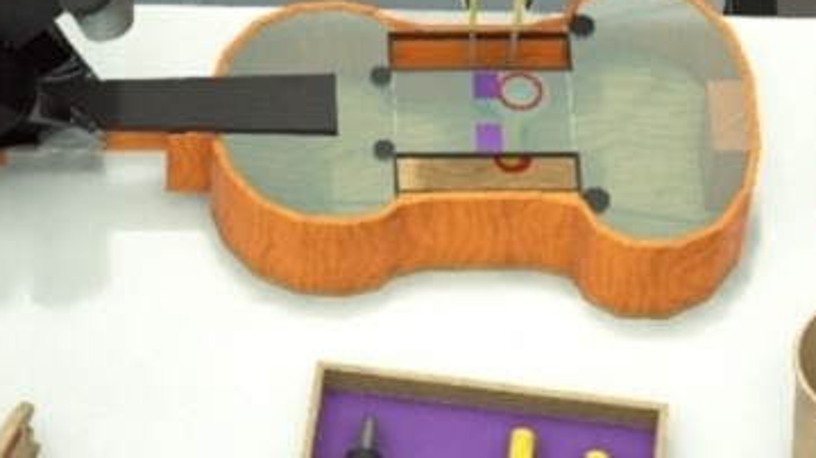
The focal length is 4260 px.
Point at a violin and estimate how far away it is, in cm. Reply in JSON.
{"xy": [653, 200], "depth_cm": 199.5}
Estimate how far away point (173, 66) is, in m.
2.10
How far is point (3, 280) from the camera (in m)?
2.02
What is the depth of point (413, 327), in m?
2.01
